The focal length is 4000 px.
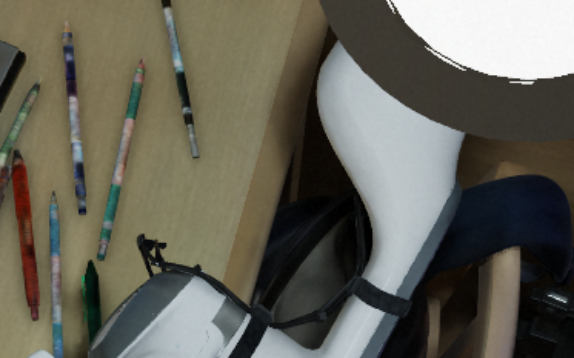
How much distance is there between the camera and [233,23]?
3456mm

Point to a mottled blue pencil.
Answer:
[54,209]

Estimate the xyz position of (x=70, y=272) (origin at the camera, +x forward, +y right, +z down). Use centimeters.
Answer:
(337.3, -18.3, 7.9)

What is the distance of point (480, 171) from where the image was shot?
4.233 m

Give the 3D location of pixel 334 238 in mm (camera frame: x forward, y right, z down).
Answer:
(3356, 40, 50)

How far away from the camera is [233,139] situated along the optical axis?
11.219 ft

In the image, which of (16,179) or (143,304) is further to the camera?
(16,179)

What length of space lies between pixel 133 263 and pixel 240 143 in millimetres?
142

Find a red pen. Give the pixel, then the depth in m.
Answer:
(25,248), 3.367 m

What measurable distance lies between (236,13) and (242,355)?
27.81 inches

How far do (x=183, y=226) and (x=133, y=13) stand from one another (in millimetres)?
201

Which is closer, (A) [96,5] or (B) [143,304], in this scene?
(B) [143,304]

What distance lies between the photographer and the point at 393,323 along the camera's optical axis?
283.0 cm

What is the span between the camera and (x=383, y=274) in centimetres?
282.8

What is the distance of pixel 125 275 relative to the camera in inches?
132.83

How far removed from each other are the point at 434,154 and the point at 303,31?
0.660 meters

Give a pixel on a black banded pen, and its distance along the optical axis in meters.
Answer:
(174,40), 3.440 meters

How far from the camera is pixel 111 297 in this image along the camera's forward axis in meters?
3.367

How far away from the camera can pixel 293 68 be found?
3446 millimetres
